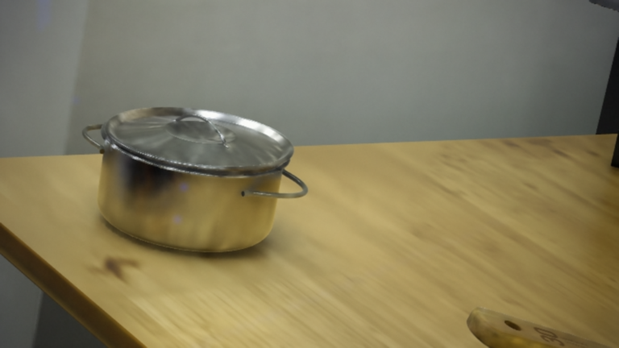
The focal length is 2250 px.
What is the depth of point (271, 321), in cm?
131.7
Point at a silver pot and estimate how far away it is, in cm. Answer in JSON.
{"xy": [155, 210], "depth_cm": 138.6}
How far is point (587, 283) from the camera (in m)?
1.470
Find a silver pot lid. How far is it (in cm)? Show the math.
Position in the image: (143, 128)
Edges: (104, 129), (294, 152)
Apparent span = sqrt((294 - 104)^2 + (152 - 129)^2) = 191 px
Real span ≈ 12.0 cm
Distance = focal length * real span / apparent span = 2250 * 12.0 / 191 = 141.4 cm
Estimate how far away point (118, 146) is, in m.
1.400
